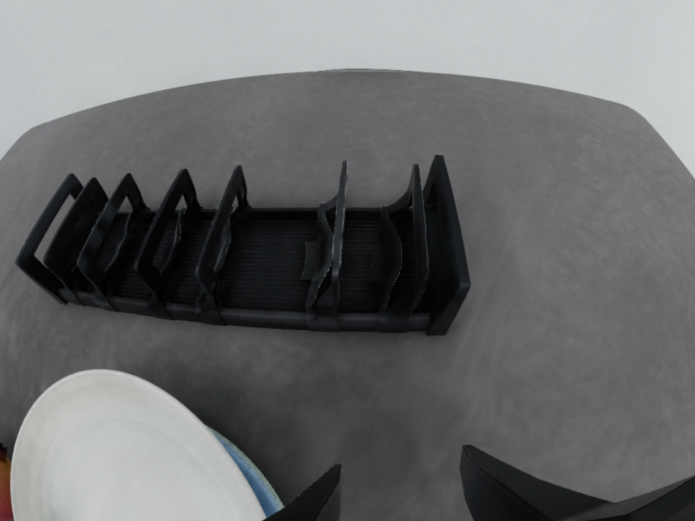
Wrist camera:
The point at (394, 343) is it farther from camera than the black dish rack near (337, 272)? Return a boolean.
true

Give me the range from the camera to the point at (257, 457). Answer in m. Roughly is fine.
I'd say 0.20 m.

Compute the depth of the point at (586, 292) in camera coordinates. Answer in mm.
The camera is 256 mm from the point at (586, 292).

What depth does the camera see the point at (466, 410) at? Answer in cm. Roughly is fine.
The point at (466, 410) sits about 21 cm away.

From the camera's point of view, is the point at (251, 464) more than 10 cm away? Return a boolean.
true

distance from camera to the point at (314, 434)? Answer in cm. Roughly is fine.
I'd say 21 cm.

